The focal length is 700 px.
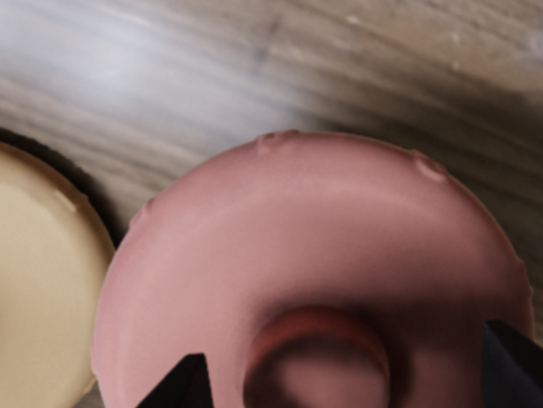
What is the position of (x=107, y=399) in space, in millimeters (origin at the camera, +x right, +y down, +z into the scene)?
(-30, 36, 141)

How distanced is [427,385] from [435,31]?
10.2 cm

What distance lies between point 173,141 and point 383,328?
0.322ft

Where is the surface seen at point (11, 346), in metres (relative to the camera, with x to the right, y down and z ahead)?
(-0.070, 0.038, 0.206)

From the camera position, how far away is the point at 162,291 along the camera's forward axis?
0.429 ft

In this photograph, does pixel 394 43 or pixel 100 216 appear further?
pixel 100 216

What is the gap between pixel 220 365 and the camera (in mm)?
134

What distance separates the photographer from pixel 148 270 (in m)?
0.130

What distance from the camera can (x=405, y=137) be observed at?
0.200 metres

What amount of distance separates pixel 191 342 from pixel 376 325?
34mm

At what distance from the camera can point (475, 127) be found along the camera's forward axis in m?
0.198

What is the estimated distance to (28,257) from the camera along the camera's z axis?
7.80 inches

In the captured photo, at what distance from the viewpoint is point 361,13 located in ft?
0.624

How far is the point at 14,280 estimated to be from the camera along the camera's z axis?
0.200 metres

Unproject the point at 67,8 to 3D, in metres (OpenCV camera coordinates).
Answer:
(-0.056, -0.053, 0.195)

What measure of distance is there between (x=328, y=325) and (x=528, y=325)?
0.039m

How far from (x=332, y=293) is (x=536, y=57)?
0.107m

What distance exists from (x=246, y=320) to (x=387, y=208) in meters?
0.033

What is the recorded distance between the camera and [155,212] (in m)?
0.130
